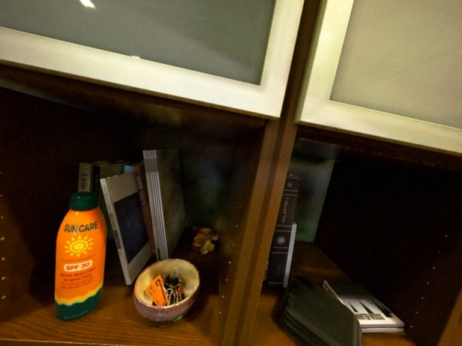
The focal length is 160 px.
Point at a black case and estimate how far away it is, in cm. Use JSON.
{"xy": [325, 316], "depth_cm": 28.1}
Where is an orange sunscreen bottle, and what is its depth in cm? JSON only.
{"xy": [72, 238], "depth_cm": 22.8}
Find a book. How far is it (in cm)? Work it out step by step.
Position in the image: (164, 228)
Endpoints: (160, 149), (172, 252)
Size in the image = sqrt((172 - 160)^2 + (252 - 149)^2) = 104 px
Actual size ≈ 26.7 cm
Depth = focal length * actual size / size in the image = 160 * 26.7 / 104 = 41.1 cm
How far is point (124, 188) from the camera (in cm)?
34.0
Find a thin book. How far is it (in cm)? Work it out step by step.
Position in the image: (123, 218)
Endpoints: (116, 175), (140, 270)
Size in the image = sqrt((140 - 116)^2 + (270 - 175)^2) = 98 px
Actual size ≈ 21.5 cm
Depth = focal length * actual size / size in the image = 160 * 21.5 / 98 = 35.1 cm
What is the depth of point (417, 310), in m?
0.312
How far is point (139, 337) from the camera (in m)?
0.243
